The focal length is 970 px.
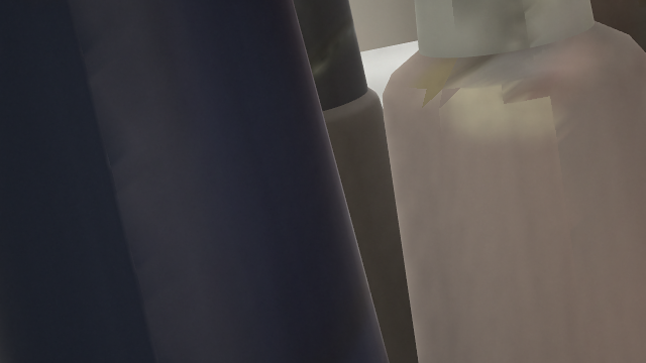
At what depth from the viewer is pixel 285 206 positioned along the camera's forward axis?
12.1 centimetres

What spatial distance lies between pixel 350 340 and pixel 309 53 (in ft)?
0.367

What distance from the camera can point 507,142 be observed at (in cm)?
15.0

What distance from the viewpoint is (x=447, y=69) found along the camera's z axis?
0.157m

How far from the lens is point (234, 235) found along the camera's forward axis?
117mm

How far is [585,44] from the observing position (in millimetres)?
154

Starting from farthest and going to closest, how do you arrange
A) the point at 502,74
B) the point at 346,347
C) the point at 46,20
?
1. the point at 502,74
2. the point at 346,347
3. the point at 46,20

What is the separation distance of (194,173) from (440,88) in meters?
0.055

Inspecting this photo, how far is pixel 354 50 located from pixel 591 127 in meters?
0.098

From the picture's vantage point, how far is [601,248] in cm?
15.5

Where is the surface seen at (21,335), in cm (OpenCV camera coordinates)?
(-3.8, 1.9, 12.2)

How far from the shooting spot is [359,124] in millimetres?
235

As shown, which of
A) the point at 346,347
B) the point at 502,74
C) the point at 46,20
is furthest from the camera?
the point at 502,74

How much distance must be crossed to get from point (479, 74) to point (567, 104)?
14mm

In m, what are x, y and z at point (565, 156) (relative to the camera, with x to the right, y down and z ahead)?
(0.038, -0.004, 0.150)

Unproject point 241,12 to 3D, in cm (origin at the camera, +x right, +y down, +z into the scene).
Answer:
(-1.0, -2.0, 11.7)

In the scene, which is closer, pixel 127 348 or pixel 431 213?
pixel 127 348

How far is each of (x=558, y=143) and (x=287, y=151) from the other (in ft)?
0.161

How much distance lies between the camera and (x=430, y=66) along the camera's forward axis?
16.0 cm

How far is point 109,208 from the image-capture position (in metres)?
0.113

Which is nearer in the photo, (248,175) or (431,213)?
(248,175)

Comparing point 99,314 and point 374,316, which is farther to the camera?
point 374,316
